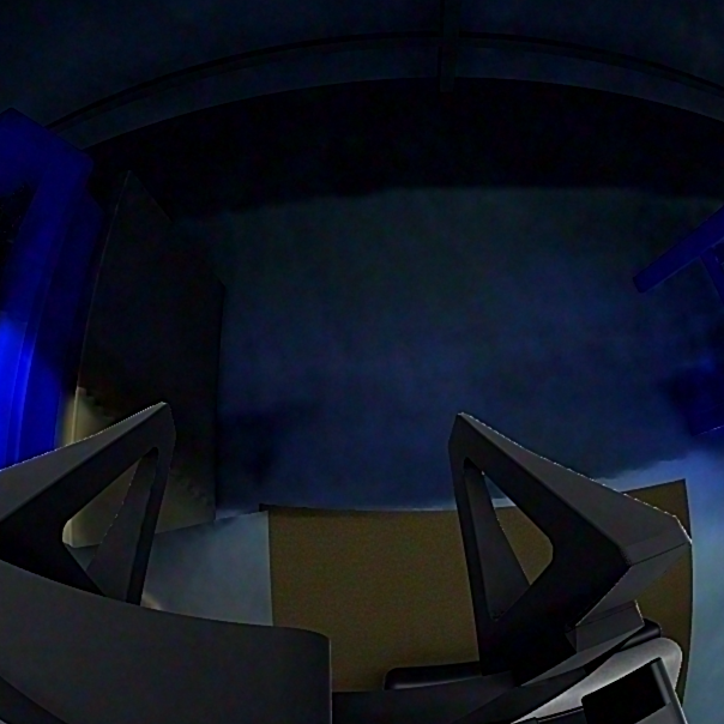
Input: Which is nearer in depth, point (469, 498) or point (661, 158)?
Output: Point (469, 498).
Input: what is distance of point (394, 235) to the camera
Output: 74.0 cm.
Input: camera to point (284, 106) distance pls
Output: 88.2 cm.
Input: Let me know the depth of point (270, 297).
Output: 71.9 cm.
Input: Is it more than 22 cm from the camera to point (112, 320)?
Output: Yes.
